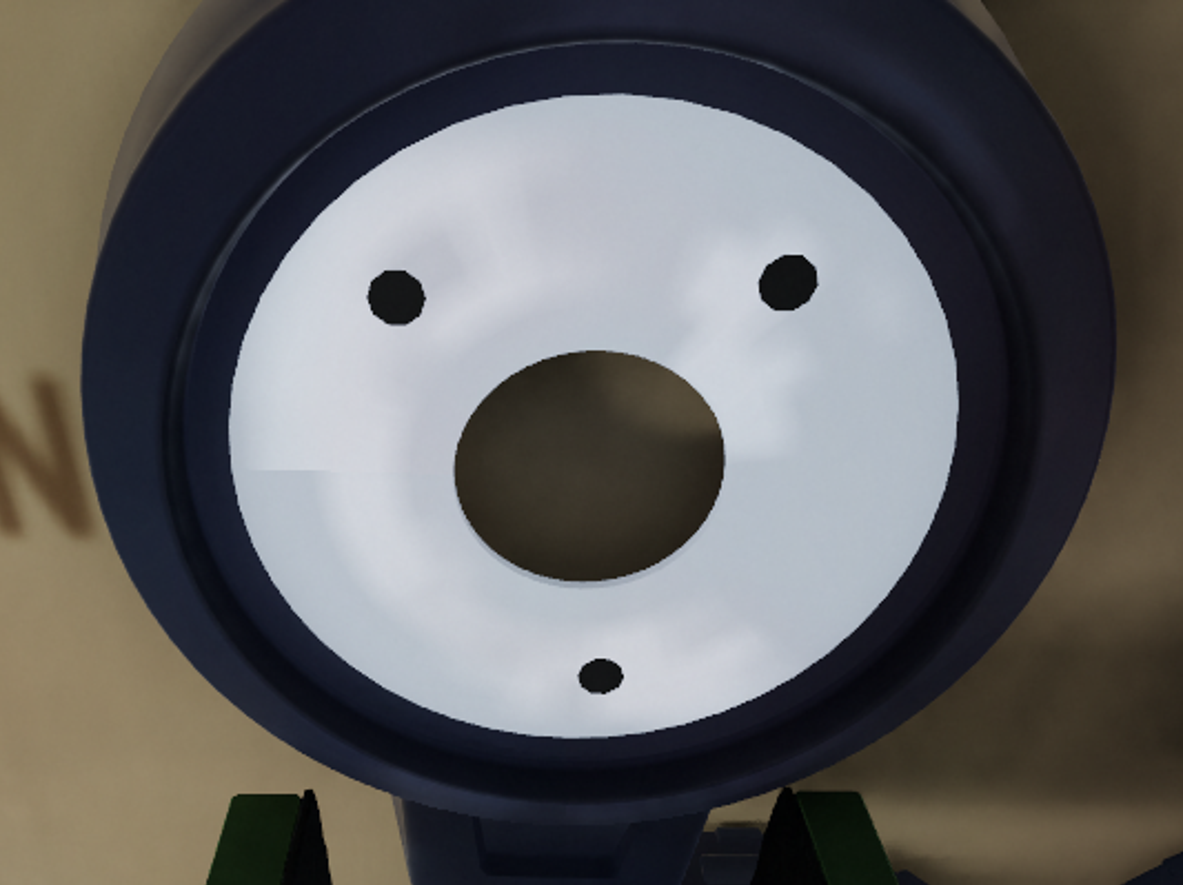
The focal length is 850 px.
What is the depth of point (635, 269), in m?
0.062
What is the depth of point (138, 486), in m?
0.066
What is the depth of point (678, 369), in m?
0.066
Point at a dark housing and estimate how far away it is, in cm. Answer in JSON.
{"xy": [371, 300], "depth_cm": 6.3}
